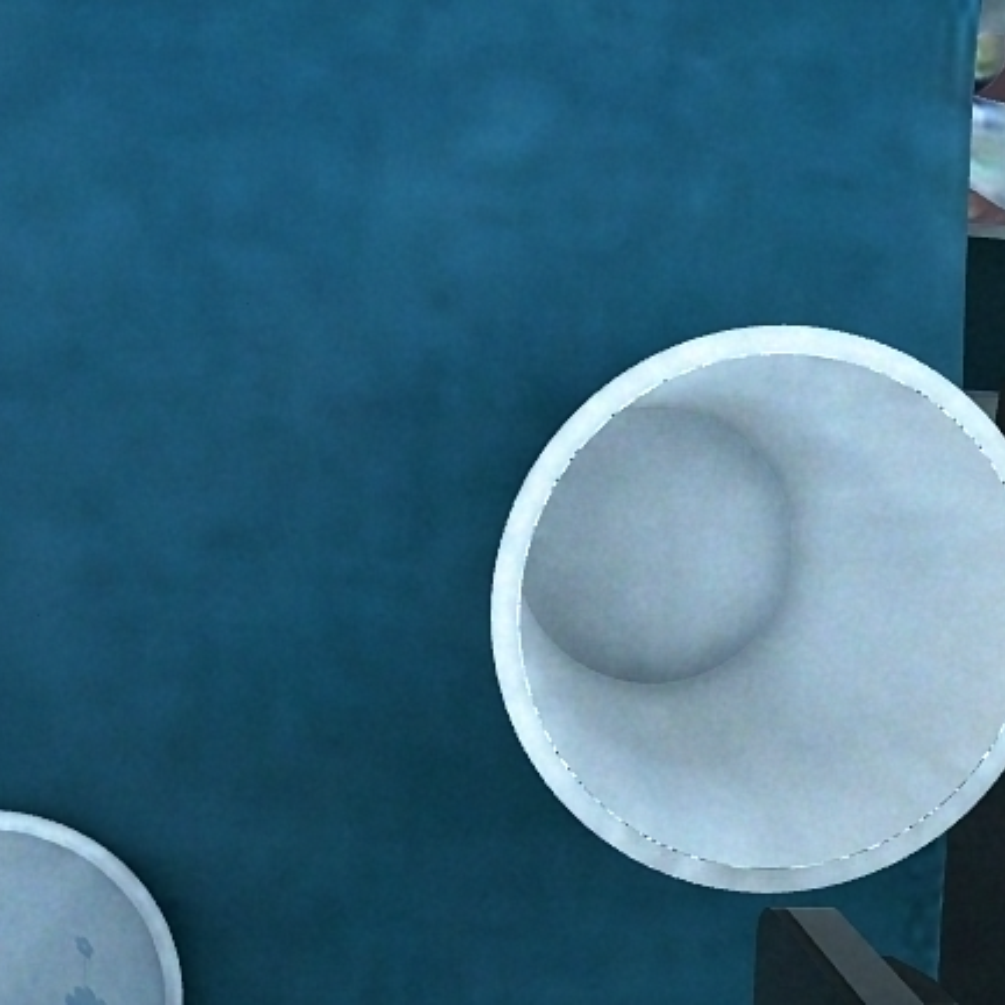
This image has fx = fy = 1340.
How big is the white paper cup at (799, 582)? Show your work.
True span ~ 7.3 cm
Opposite edges: (571, 811), (976, 406)
Span in pixels = sqrt((976 - 571)**2 + (811 - 406)**2) = 573 px
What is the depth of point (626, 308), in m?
0.254
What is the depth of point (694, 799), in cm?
19.6
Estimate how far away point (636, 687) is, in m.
0.250
